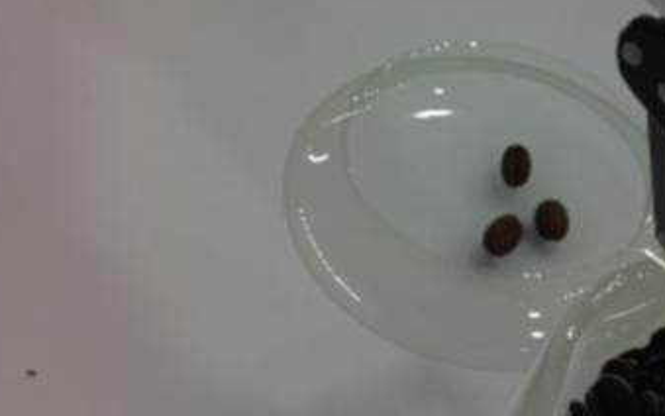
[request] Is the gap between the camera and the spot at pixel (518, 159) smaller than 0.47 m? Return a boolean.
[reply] False
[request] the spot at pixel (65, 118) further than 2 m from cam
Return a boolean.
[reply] False
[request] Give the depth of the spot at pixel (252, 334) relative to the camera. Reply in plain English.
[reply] 0.879 m or so.
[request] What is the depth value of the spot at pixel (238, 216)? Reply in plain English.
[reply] I'd estimate 0.902 m.
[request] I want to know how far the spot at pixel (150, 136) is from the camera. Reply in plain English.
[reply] Maybe 0.914 m.
